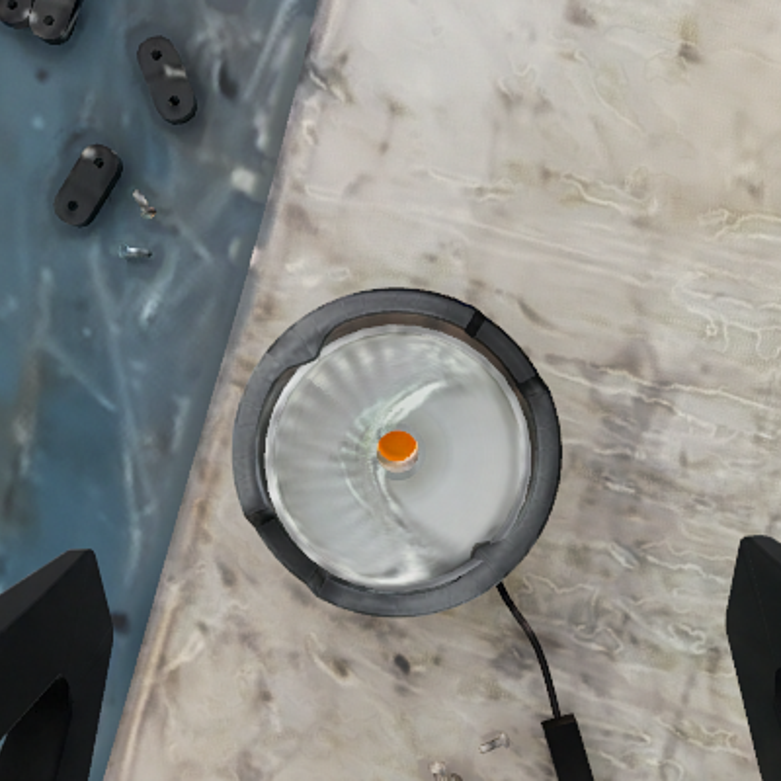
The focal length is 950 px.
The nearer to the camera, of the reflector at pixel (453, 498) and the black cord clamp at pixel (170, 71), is the reflector.
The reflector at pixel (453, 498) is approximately 0.049 m in width.
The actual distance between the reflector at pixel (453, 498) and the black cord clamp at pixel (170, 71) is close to 0.125 m.
